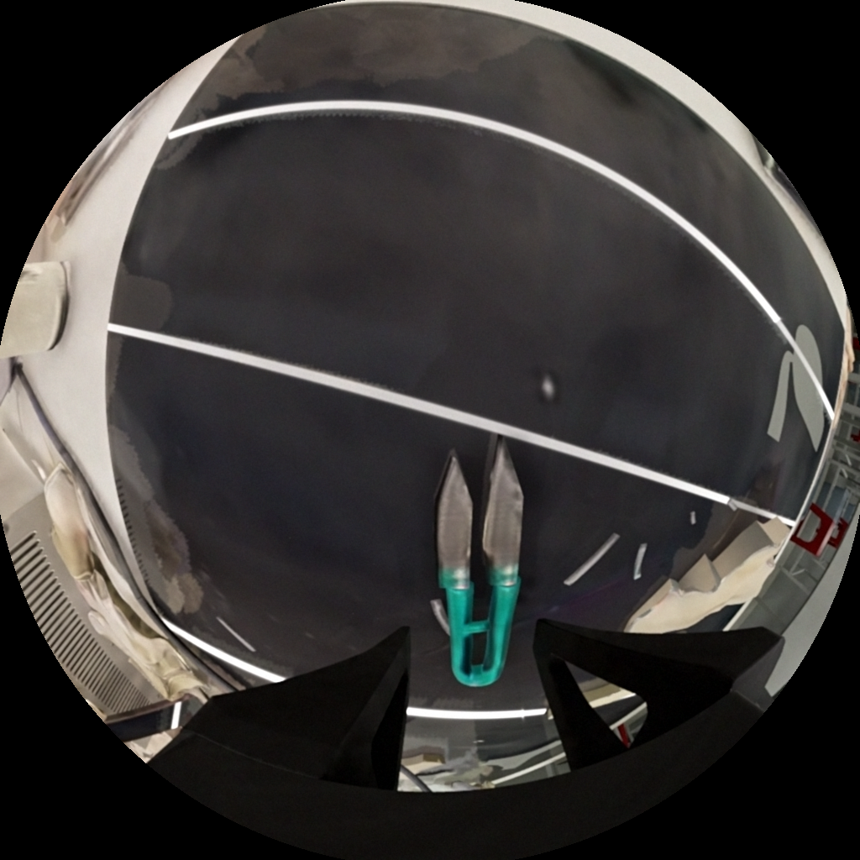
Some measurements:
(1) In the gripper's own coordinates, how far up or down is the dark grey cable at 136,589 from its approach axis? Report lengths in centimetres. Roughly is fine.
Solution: 2 cm down
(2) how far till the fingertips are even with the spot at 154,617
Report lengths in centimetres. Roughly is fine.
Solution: ~2 cm
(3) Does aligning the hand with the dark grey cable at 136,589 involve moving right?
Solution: No
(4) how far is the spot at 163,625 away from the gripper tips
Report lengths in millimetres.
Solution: ~182 mm
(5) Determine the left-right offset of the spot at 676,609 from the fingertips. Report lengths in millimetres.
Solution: 102 mm right
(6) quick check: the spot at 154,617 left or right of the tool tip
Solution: Left
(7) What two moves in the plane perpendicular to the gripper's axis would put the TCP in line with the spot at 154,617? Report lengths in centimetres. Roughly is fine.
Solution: 18 cm left, 4 cm down
